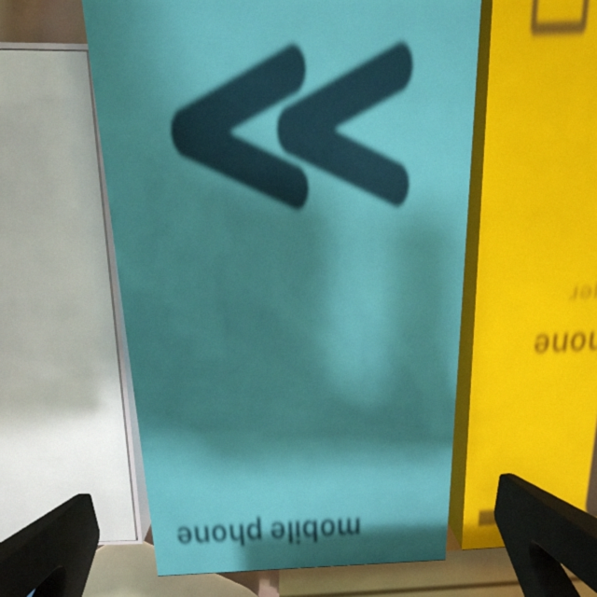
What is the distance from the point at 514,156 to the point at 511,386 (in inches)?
2.45

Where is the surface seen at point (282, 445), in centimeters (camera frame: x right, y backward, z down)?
(-0.5, -11.8, 4.2)

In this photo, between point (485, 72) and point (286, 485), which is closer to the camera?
point (485, 72)

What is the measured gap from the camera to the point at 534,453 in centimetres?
12.1

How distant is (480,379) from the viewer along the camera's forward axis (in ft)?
0.376

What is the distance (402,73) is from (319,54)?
0.020 meters

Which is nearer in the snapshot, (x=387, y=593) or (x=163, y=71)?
(x=163, y=71)

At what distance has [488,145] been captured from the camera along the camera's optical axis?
0.100 m

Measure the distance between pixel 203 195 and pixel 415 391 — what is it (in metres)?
0.078

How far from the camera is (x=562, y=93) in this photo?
9.8 cm

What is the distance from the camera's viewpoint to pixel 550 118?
99 mm

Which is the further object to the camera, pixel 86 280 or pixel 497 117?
pixel 86 280

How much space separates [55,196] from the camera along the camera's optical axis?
11.8cm

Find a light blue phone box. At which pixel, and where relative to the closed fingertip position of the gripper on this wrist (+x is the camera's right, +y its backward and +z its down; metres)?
[270,442], offset (-0.008, -0.016, -0.009)

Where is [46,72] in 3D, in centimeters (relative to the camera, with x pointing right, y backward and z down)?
(-6.8, -11.1, -6.1)

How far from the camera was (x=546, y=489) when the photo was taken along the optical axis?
0.124 metres

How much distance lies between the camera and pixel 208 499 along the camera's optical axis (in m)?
0.121

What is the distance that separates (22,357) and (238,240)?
82 millimetres
